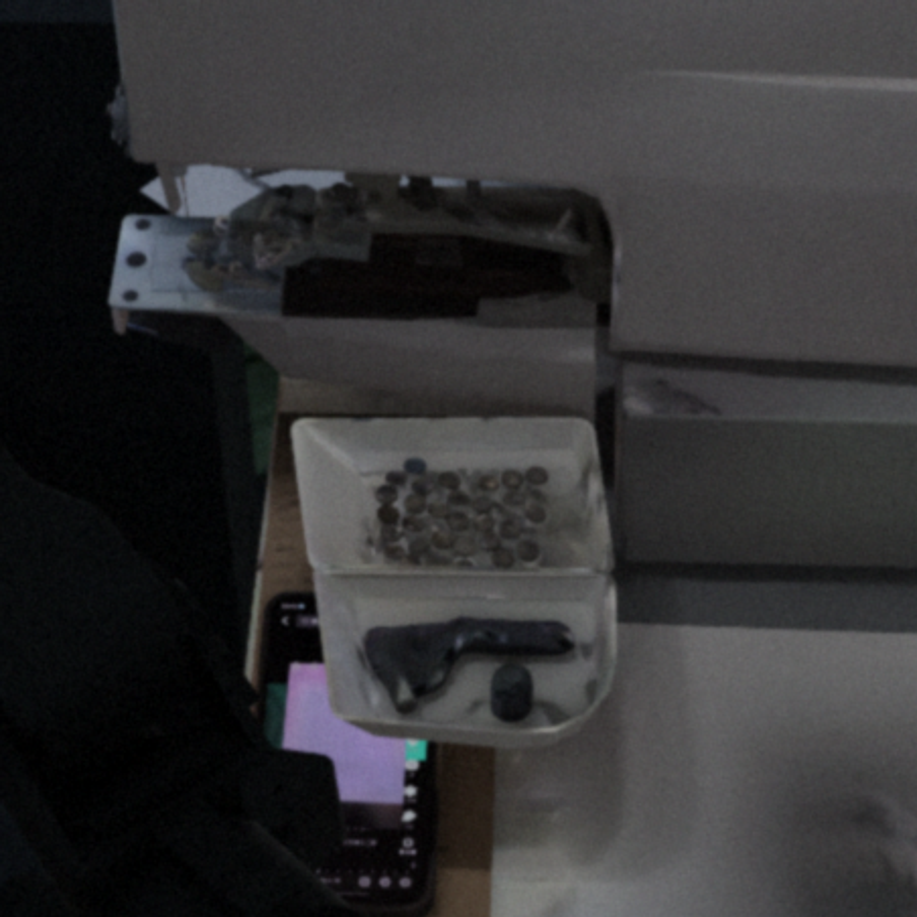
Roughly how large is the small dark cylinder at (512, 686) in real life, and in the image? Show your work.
True size ~ 2.4 cm
Opposite edges: (512, 663), (512, 721)
Apparent size = 721 - 663 = 58 px
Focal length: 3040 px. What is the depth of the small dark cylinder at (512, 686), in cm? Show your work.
Depth = focal length * true size / apparent size = 3040 * 2.4 / 58 = 125.8 cm
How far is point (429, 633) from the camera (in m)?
1.271
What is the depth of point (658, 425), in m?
1.320
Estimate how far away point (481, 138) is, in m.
1.242
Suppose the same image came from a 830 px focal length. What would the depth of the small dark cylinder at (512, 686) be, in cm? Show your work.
Depth = focal length * true size / apparent size = 830 * 2.4 / 58 = 34.3 cm
